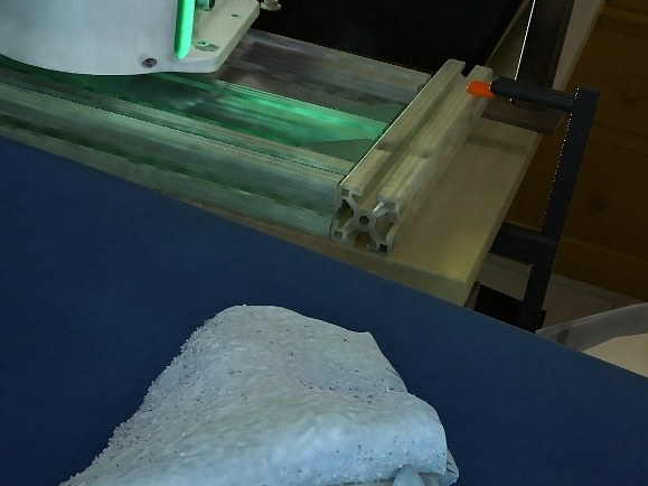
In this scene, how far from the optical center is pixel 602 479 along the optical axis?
0.344 meters

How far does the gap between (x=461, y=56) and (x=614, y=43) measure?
49.86 inches

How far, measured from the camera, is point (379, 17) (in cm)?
91.6

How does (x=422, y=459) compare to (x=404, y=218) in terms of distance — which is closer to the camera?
(x=422, y=459)

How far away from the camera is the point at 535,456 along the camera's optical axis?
1.147ft

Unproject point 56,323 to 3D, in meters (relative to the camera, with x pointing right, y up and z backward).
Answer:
(-0.093, -0.028, -0.373)

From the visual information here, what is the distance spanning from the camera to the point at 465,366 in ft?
1.286

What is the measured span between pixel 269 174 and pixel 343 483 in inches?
15.03

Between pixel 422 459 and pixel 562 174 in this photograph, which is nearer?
pixel 422 459

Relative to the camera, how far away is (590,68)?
2108mm

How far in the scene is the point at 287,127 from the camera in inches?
27.59

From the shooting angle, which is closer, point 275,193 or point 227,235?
point 227,235

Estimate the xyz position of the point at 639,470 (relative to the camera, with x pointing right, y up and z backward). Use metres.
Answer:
(0.104, -0.075, -0.352)

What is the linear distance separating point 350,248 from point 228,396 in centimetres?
36.8

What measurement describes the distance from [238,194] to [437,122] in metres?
0.160

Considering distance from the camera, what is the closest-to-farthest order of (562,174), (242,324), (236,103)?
(242,324), (236,103), (562,174)

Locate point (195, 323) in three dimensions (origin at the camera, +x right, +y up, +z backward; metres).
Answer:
(-0.047, -0.029, -0.387)

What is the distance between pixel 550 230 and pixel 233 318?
0.529 metres

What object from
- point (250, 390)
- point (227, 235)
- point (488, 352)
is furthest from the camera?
point (227, 235)

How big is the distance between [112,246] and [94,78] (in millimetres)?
335

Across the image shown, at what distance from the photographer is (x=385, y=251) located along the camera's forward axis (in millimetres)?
634

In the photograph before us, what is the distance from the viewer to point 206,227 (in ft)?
1.503

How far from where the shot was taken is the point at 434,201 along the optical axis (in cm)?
70.8
